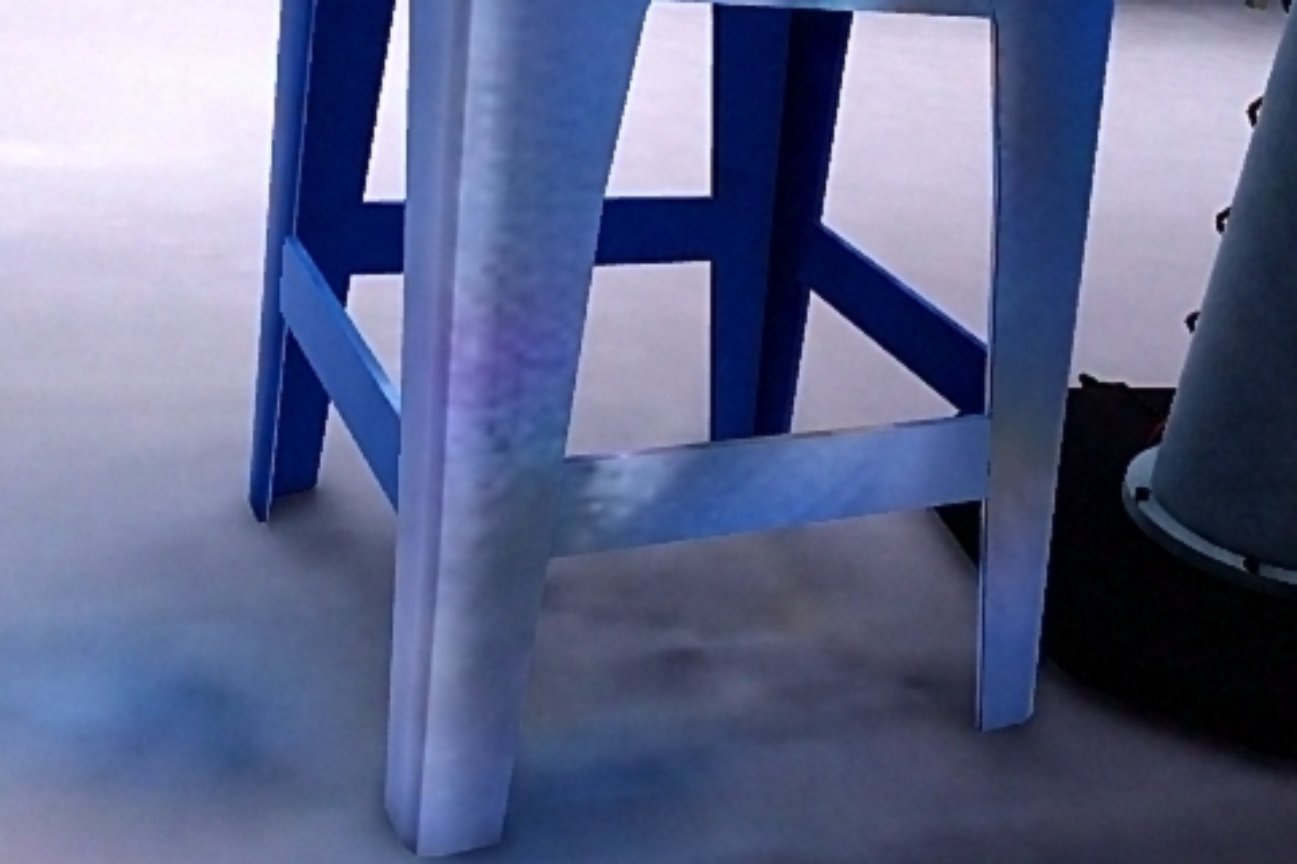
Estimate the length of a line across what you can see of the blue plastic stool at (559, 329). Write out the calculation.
Actual size ≈ 43.4 cm
Opposite edges: (261, 310), (1070, 362)
Size in the image = √((1070 - 261)² + (362 - 310)²) = 811 px
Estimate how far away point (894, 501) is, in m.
0.73
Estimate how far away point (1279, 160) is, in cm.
88.4
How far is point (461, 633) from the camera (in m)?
0.64
